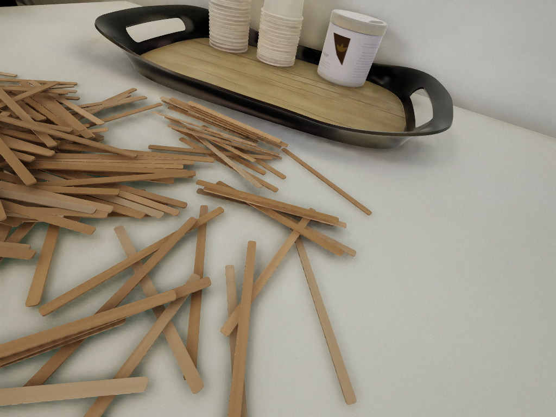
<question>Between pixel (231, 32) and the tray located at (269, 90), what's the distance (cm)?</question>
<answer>15.6 cm</answer>
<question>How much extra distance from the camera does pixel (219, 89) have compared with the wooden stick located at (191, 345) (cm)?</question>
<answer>16.0 cm</answer>
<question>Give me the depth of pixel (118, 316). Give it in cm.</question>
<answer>11.8 cm</answer>
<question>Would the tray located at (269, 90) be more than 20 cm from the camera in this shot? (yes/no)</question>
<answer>yes</answer>
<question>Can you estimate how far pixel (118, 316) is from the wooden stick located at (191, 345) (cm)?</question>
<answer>3.6 cm</answer>
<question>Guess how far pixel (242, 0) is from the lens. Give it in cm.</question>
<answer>39.2 cm</answer>
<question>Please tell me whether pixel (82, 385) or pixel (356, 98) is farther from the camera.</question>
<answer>pixel (356, 98)</answer>
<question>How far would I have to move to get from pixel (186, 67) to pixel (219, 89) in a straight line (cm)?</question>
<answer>12.1 cm</answer>
